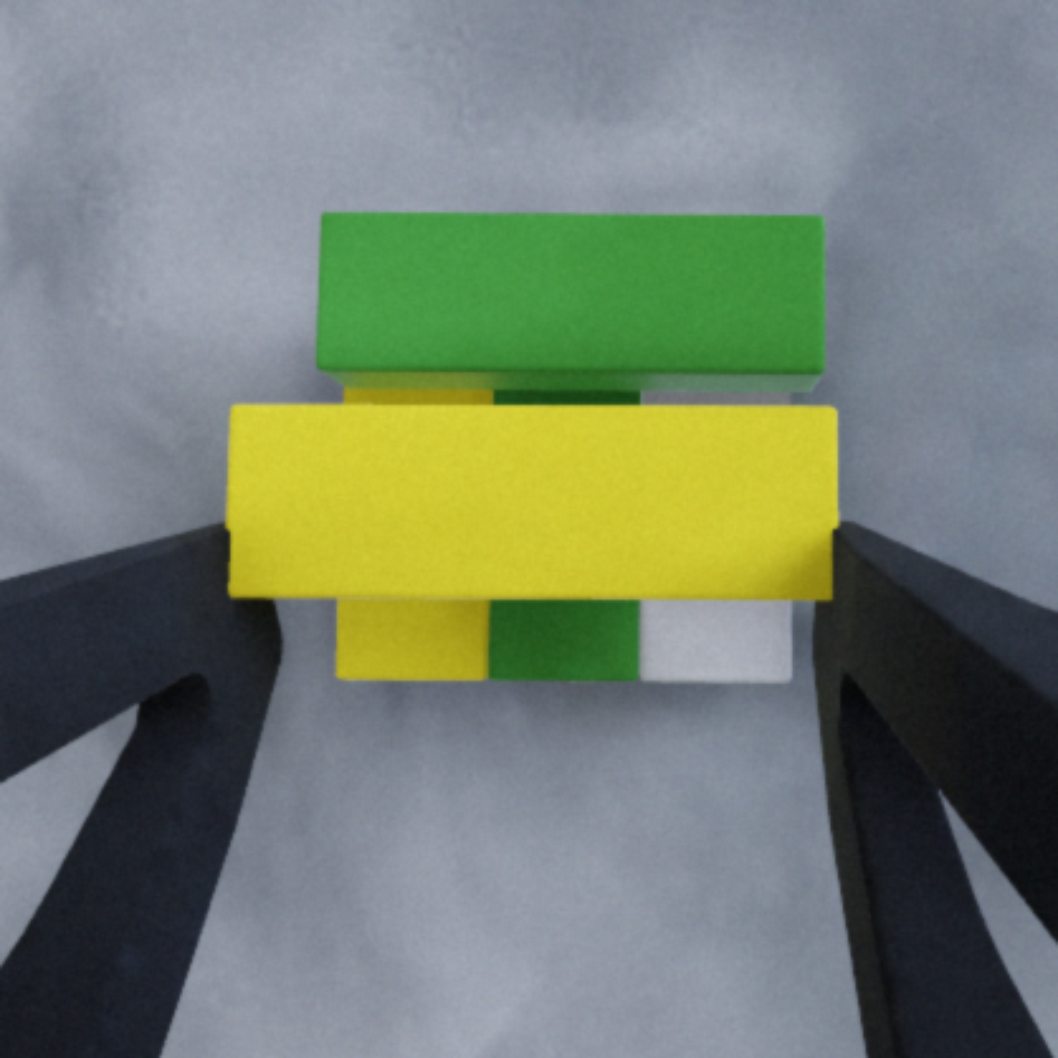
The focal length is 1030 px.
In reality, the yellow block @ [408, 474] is 1.6 cm wide.
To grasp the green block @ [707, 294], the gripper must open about 1.8 cm.
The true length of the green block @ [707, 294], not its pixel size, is 5.1 cm.
